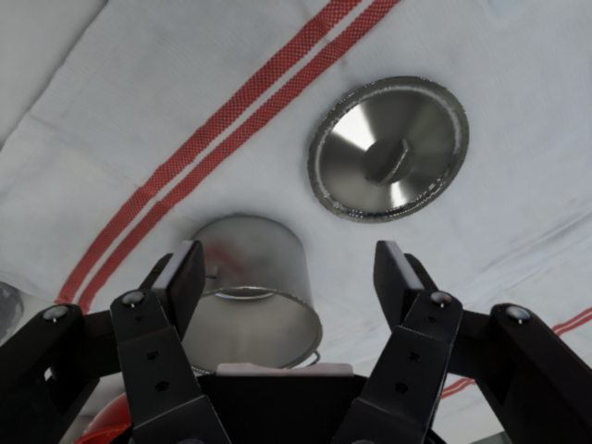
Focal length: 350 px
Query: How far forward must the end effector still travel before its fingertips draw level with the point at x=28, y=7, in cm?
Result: 4.6 cm.
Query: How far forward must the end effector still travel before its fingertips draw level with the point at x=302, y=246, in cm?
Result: 8.6 cm.
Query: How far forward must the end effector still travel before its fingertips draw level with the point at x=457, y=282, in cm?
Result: 12.2 cm.
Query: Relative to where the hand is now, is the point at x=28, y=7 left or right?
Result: From what I can see, left.
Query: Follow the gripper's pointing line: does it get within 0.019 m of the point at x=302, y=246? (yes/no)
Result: No
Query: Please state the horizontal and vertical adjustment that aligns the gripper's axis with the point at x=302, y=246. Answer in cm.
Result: Move 0.7 cm right and 4.3 cm down.
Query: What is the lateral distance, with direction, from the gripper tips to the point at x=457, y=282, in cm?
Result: Around 14.3 cm right.
